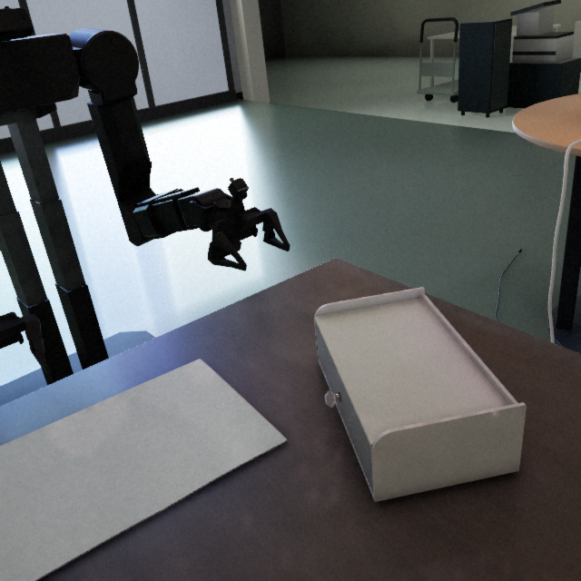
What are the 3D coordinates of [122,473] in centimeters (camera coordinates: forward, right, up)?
(60.2, -17.5, -19.0)

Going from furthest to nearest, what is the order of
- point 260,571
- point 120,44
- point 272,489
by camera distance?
point 120,44 → point 272,489 → point 260,571

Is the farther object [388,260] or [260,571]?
[388,260]

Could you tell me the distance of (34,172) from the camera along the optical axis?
124.4 centimetres

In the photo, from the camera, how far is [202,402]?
2.278 ft

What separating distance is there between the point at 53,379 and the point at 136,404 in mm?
806

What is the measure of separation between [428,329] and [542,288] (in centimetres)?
190.1

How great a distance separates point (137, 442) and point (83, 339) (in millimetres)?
858

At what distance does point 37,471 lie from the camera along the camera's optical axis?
617 millimetres

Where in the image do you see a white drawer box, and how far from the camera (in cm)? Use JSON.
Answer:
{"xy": [391, 398], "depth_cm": 56.2}

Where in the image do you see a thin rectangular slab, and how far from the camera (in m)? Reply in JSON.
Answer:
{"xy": [74, 457], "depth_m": 0.630}

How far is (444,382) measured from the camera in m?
0.576

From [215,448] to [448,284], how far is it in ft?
6.562

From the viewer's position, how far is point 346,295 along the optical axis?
0.903 metres

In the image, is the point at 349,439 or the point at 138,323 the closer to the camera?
the point at 349,439

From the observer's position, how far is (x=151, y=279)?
2805 mm

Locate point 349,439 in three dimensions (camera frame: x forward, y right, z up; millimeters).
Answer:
(618, 62, -159)

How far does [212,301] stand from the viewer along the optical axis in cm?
253.4

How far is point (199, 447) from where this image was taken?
62.5 cm
